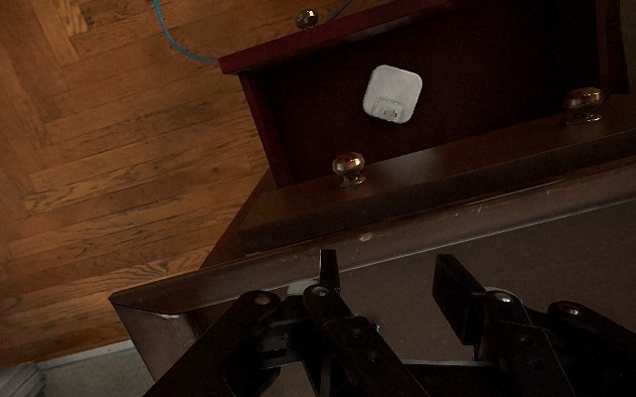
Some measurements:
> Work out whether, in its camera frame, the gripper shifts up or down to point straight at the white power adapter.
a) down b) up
b
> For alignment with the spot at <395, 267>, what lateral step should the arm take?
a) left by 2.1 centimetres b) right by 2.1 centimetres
b
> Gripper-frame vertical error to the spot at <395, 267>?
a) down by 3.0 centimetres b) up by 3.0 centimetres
a
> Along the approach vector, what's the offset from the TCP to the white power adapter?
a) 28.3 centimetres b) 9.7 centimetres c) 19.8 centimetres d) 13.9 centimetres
a
